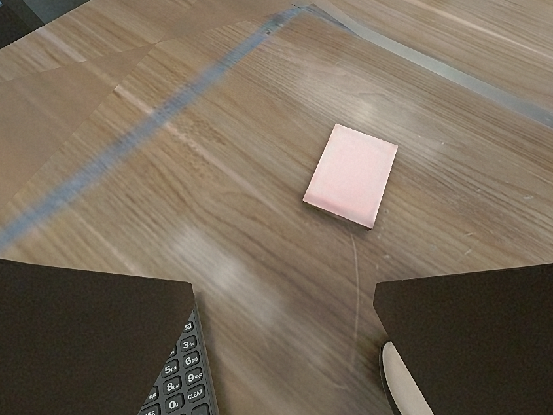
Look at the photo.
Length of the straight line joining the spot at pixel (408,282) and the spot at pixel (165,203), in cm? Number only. 18.4
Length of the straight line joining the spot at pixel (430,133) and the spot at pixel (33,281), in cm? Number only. 27.2
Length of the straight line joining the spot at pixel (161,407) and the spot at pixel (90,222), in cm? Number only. 14.4
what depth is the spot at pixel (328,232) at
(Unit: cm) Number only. 18.0
